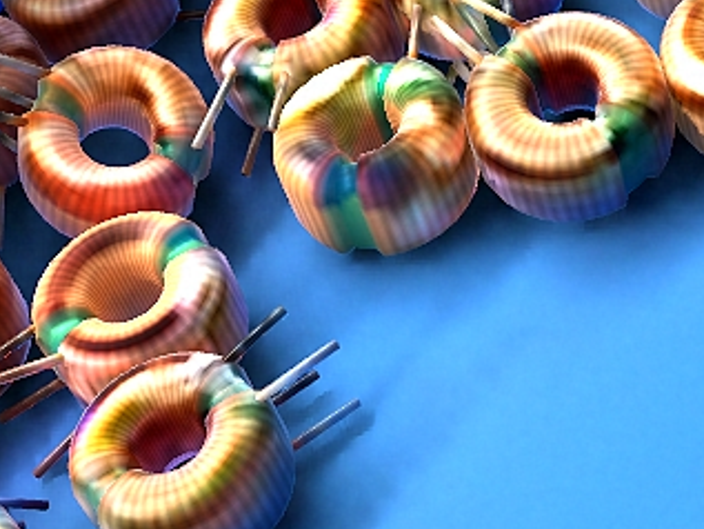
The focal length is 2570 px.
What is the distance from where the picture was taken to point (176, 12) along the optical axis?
1.017 ft

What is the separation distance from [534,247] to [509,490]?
0.100ft

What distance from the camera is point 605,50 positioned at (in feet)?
0.893

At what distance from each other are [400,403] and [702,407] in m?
0.032

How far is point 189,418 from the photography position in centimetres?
26.3

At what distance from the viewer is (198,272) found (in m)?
0.270

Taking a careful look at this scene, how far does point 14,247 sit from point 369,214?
0.156 feet

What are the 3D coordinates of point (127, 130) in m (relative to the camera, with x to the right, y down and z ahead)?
(-0.026, -0.016, 0.303)

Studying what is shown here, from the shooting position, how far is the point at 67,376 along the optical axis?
27.0 centimetres

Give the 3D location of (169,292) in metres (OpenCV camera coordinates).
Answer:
(-0.019, 0.003, 0.269)

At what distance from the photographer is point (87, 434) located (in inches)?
10.25

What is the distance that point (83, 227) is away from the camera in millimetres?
284

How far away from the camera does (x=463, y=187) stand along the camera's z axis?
10.92 inches

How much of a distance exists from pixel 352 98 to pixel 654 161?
0.034 metres

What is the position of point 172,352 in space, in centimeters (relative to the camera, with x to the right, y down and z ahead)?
(-1.9, 0.9, 26.6)

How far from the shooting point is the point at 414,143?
0.272 metres
